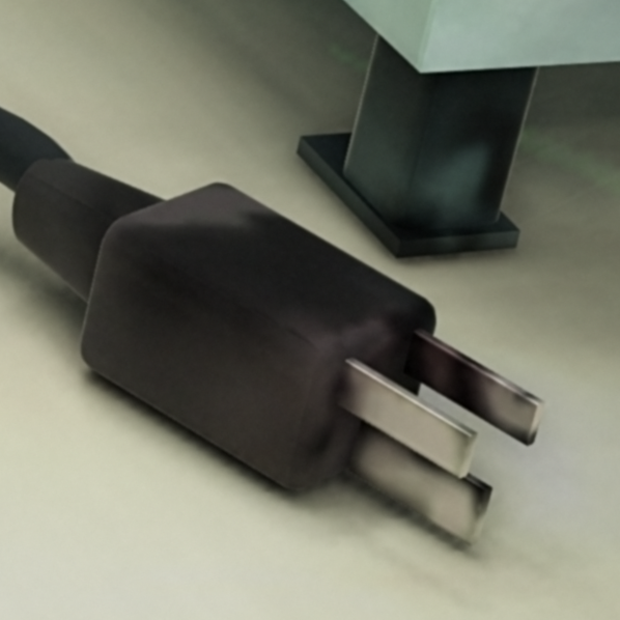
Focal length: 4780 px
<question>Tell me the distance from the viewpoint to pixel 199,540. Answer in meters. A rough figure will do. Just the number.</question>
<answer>0.52</answer>
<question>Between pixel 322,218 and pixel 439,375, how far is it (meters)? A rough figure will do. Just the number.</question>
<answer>0.06</answer>
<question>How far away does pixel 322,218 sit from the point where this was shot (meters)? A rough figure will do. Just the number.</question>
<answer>0.60</answer>
